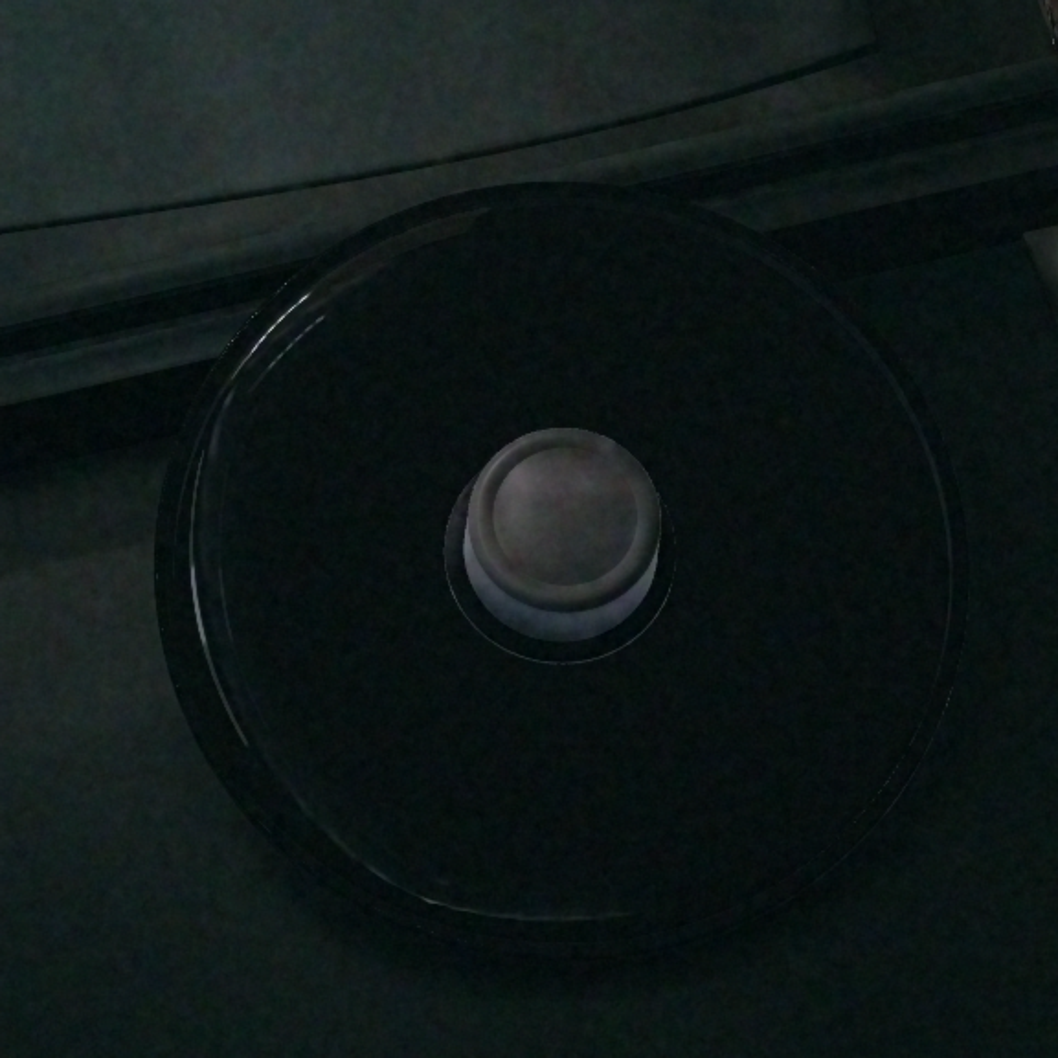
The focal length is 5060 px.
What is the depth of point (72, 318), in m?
0.750
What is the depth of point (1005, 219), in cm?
77.5
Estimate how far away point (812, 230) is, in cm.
76.1
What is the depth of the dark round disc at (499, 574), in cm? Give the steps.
True size ≈ 11.8 cm
Edge pixels: (154, 574), (969, 574)
Apparent size = 969 - 154 = 815 px
Depth = focal length × true size / apparent size = 5060 × 11.8 / 815 = 73.3 cm
